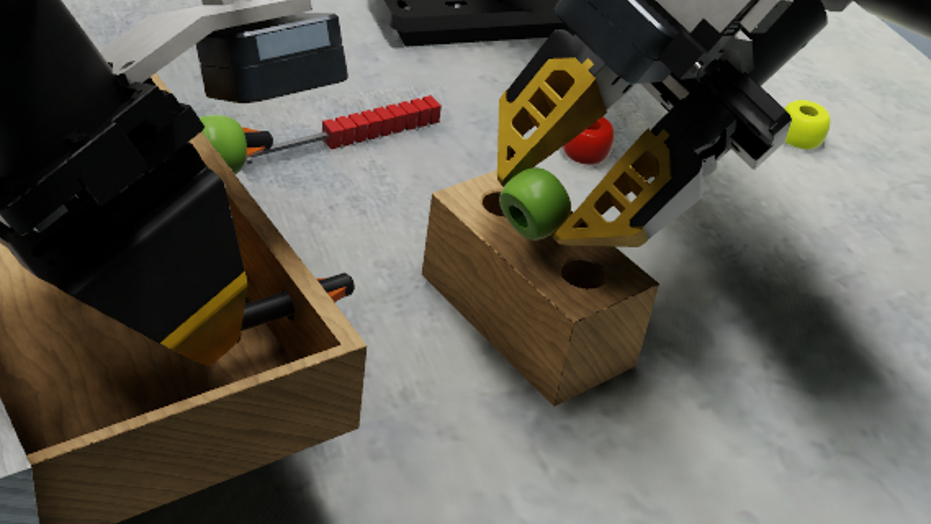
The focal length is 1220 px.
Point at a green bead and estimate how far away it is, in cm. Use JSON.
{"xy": [539, 189], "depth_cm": 50.3}
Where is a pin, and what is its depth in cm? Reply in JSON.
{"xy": [260, 315], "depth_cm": 44.2}
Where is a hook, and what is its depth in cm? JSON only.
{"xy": [334, 130], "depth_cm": 66.4}
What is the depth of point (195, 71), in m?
0.72
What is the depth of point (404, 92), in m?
0.73
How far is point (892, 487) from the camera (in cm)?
51.5
